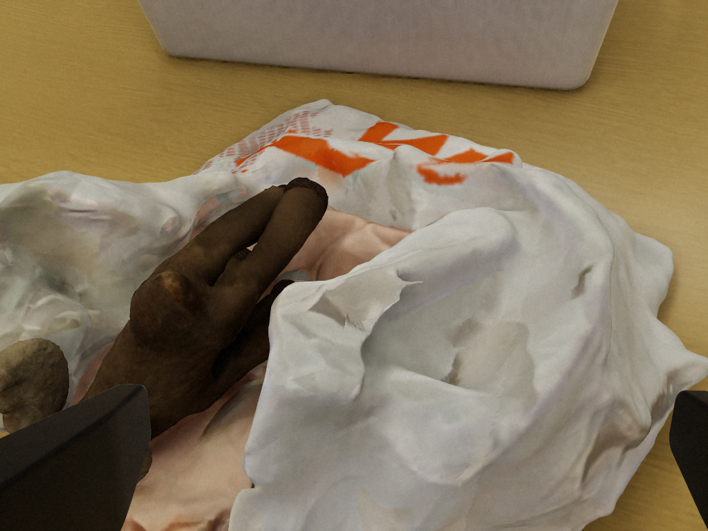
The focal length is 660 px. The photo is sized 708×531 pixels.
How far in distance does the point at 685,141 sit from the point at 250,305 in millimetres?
348

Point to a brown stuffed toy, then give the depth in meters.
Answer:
[213, 300], 0.313 meters

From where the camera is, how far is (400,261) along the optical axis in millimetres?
278

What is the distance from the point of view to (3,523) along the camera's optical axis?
0.07m

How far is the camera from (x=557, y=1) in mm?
438

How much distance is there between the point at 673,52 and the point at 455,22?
0.622 ft

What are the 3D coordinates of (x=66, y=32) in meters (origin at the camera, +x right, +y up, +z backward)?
(-0.263, 0.213, -0.599)

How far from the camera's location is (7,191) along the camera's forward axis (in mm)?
327

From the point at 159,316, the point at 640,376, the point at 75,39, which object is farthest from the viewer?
the point at 75,39

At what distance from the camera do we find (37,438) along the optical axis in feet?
0.27

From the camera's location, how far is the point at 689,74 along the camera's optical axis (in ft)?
1.67

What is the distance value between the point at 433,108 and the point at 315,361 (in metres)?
0.33

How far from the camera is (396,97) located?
0.52 m

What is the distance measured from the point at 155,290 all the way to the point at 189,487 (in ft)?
0.34

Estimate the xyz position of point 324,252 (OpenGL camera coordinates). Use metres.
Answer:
(-0.017, 0.008, -0.385)

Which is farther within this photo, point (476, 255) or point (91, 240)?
point (91, 240)

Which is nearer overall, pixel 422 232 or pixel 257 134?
pixel 422 232

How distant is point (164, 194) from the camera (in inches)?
16.03
